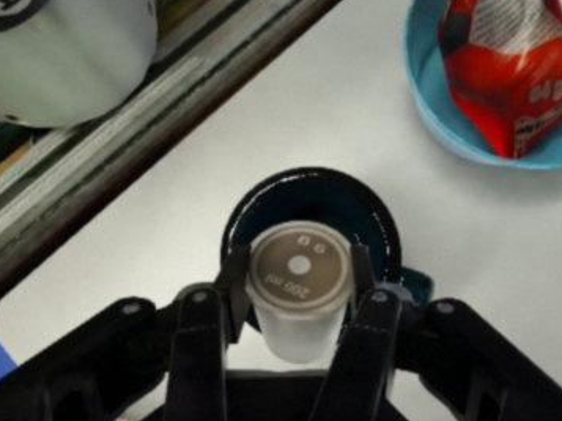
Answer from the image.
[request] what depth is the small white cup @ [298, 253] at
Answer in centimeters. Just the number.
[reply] 16.7
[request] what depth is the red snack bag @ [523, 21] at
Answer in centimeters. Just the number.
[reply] 26.2
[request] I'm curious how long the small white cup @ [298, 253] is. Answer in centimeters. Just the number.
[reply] 6.2
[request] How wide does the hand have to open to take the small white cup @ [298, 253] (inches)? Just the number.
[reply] 1.6
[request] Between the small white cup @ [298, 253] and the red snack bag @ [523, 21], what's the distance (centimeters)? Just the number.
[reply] 21.3
